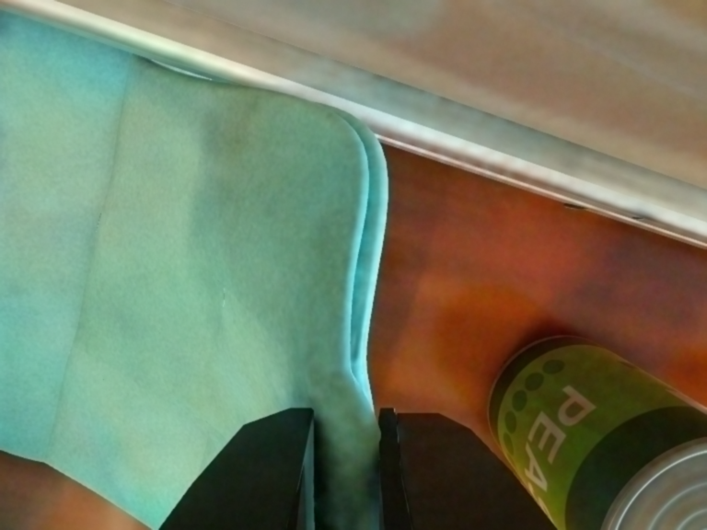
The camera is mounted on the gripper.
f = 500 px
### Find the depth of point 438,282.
5.7 in.

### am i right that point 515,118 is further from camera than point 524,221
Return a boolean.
False

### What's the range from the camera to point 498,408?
5.7 in.

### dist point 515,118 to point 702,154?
1.1 in.

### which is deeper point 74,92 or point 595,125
Point 74,92.

